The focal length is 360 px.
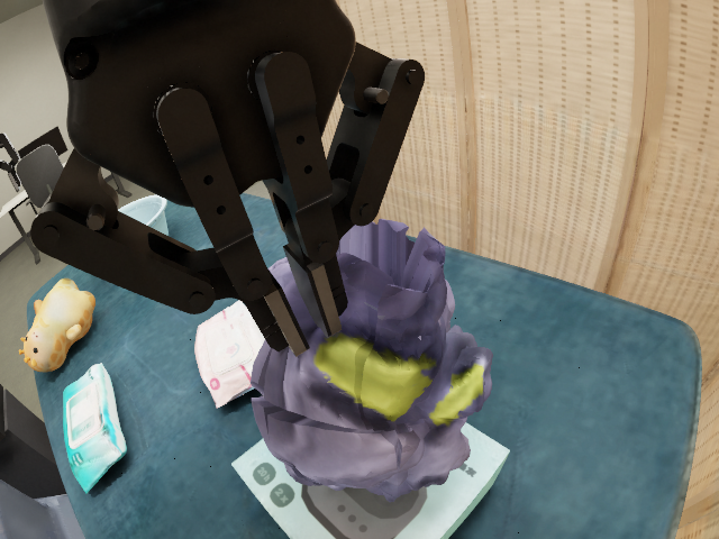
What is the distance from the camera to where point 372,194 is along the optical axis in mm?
119

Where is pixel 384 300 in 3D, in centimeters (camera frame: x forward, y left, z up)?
(13.6, -1.0, -1.2)

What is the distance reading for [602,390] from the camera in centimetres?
33.6

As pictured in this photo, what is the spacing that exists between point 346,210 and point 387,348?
0.195 feet

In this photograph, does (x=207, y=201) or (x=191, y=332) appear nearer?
(x=207, y=201)

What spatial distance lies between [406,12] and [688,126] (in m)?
0.787

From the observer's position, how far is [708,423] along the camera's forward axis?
1.844ft

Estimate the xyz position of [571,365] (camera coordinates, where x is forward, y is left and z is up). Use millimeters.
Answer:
(374, -258, -117)

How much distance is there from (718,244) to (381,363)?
35.81 inches

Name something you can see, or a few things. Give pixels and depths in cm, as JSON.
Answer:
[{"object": "yellow plush toy", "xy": [66, 305], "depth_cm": 52.0}, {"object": "teal wet wipes pack", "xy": [89, 445], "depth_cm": 33.1}]

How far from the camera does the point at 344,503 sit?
0.225 m

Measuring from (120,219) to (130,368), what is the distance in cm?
53.1

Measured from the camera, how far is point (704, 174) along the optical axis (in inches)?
18.62

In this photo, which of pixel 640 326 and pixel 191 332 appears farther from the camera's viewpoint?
pixel 191 332

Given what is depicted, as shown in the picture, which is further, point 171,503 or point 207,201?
point 171,503

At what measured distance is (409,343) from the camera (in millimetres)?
146

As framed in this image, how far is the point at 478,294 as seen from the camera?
1.630 ft

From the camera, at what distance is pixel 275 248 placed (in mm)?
683
